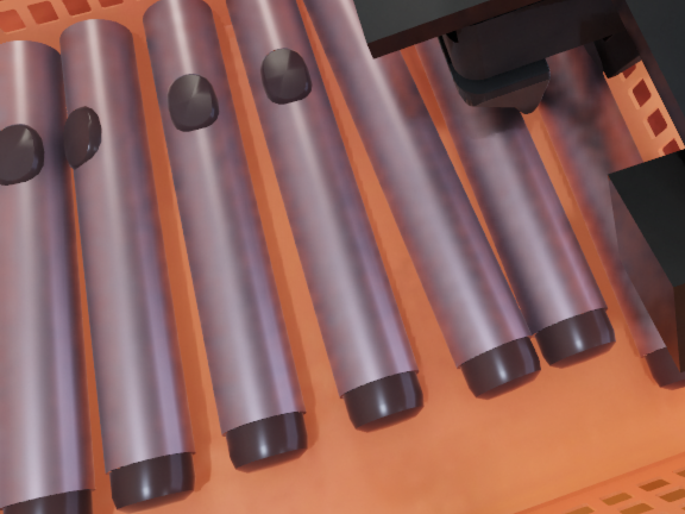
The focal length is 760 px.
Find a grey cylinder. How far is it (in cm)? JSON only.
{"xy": [341, 269], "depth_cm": 20.7}
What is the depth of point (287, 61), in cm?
23.1
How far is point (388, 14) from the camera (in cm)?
14.6
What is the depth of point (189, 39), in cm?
23.6
